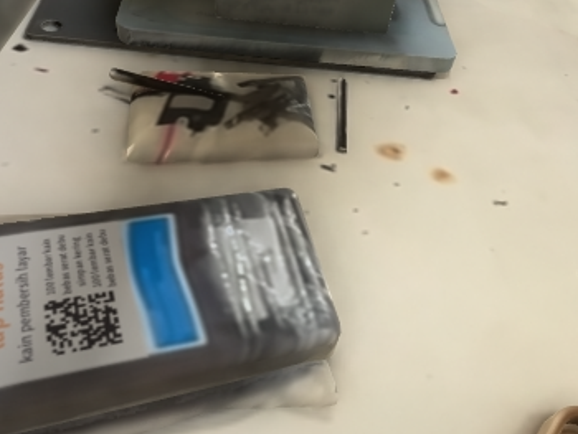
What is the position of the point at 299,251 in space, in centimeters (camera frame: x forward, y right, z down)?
(16.3, 0.4, 1.1)

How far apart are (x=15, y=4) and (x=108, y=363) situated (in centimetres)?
9.4

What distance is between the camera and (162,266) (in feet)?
0.512

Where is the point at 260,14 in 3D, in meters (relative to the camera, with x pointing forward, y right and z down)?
(0.255, -0.013, -0.096)

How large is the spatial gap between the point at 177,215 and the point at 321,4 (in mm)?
139

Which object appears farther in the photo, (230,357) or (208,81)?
(208,81)

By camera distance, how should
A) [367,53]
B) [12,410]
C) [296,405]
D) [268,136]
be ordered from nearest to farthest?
[12,410]
[296,405]
[268,136]
[367,53]

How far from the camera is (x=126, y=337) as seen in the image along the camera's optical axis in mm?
142

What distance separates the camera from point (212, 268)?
0.157 metres

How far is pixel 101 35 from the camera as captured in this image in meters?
0.253

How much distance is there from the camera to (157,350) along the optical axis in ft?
0.459

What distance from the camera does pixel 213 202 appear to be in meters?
0.173

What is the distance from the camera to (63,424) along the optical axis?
141 millimetres

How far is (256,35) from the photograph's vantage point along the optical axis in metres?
0.251

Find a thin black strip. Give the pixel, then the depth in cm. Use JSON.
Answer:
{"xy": [341, 146], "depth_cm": 22.2}

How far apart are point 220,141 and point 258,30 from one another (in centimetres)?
7.4

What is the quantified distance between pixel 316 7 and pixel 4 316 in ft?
0.612

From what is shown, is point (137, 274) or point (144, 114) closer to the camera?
point (137, 274)
